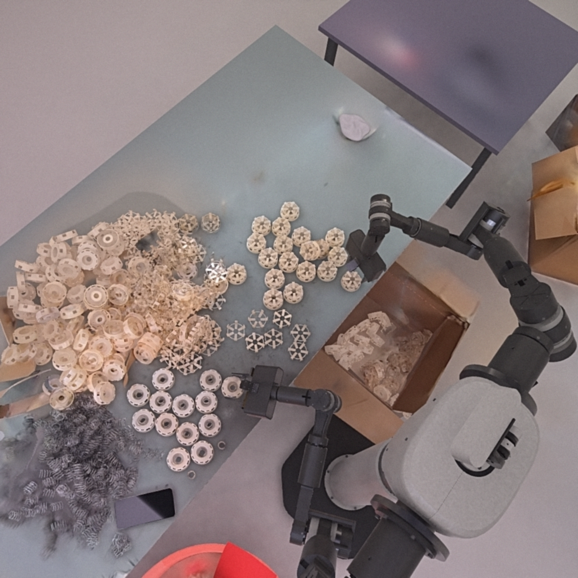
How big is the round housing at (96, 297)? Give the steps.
Actual size ≈ 6.8 cm
Edges: (96, 284), (96, 306)
Apparent size = 306 − 284 = 22 px
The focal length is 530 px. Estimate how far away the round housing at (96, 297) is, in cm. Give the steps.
Distance = focal length × actual size ÷ apparent size = 530 × 6.8 ÷ 22 = 163.8 cm
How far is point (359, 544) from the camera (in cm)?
207.5
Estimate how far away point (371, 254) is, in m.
1.550
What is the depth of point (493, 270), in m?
1.385
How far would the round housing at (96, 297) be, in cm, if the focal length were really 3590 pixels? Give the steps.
Distance = focal length × actual size ÷ apparent size = 3590 × 6.8 ÷ 22 = 1109.6 cm
